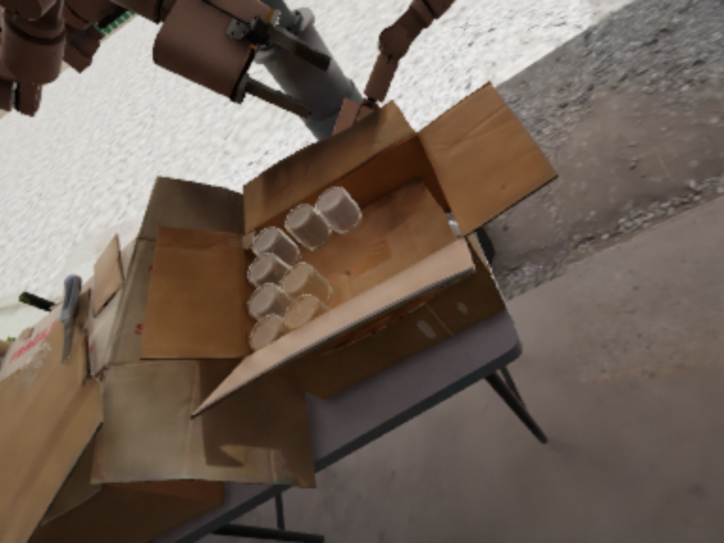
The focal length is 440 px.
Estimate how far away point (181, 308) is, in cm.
64.3
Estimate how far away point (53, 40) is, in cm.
59.4
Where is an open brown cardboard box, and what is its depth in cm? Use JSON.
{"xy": [204, 308], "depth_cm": 65.6}
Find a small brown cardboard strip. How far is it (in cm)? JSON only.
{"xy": [104, 270], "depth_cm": 82.9}
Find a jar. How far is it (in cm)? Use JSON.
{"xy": [315, 234], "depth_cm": 76.0}
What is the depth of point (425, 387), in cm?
71.3
